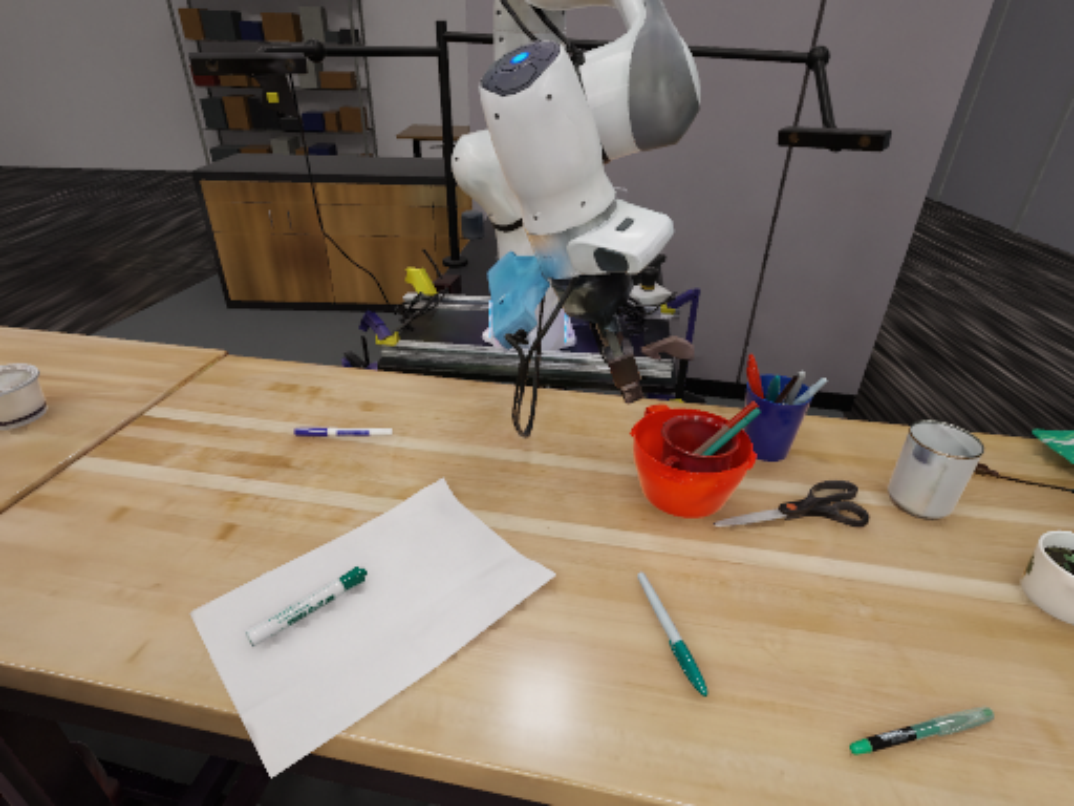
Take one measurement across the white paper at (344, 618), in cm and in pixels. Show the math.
True size ≈ 28.9 cm
Opposite edges: (231, 695), (486, 524)
Size in pixels = √((486 − 231)² + (695 − 524)²) = 307 px
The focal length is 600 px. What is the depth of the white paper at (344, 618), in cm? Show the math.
Distance from the camera = focal length × true size / size in pixels = 600 × 28.9 / 307 = 56.5 cm
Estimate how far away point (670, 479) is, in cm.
66.3
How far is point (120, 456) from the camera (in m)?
0.799
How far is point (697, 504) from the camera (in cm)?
68.0
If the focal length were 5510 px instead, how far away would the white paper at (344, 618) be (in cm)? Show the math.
Distance from the camera = focal length × true size / size in pixels = 5510 × 28.9 / 307 = 518.7 cm
